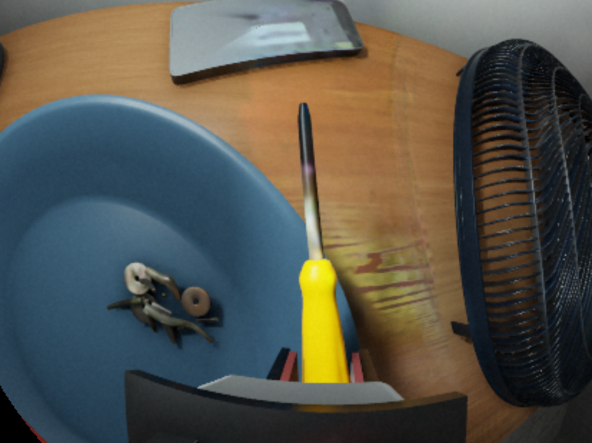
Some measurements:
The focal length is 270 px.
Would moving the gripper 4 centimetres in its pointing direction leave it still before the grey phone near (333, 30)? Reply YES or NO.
YES
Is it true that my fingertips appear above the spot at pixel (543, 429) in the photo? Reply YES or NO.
YES.
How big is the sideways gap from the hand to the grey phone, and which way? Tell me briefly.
Just about 0.4 centimetres right.
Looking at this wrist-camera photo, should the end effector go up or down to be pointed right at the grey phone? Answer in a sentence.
I'd say up.
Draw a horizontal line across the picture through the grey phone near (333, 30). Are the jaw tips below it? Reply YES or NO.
YES.
